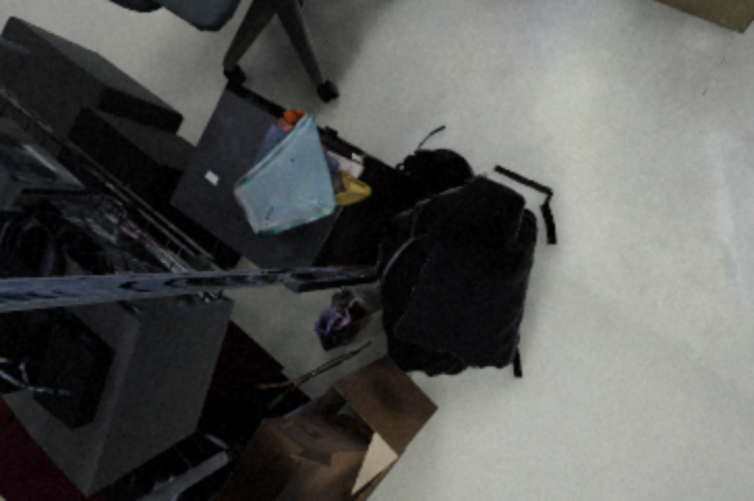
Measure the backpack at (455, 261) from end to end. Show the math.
True size ≈ 45.6 cm
Edges: (442, 374), (464, 184)
Size in the image = √((464 - 442)² + (374 - 184)²) = 191 px
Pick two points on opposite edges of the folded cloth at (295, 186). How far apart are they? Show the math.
True size ≈ 20.0 cm
Edges: (248, 223), (327, 162)
Size in the image = √((327 - 248)² + (223 - 162)²) = 100 px
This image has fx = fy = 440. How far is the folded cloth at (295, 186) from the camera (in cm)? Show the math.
Distance from the camera = focal length × true size / size in the image = 440 × 20.0 / 100 = 88.0 cm
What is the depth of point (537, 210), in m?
1.226
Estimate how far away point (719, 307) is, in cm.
107.9
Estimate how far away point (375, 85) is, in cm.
140.2
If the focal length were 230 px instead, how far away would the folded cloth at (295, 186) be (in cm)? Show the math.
Distance from the camera = focal length × true size / size in the image = 230 × 20.0 / 100 = 46.0 cm
